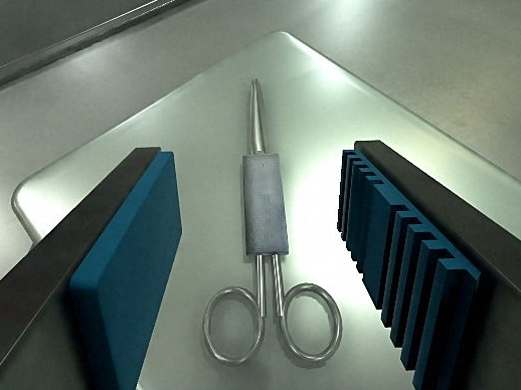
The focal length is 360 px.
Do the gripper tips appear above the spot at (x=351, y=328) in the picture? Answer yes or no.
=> Yes
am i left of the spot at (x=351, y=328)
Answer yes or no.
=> Yes
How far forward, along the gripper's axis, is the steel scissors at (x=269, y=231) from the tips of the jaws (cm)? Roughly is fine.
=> 5
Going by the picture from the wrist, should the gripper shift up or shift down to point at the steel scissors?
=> down
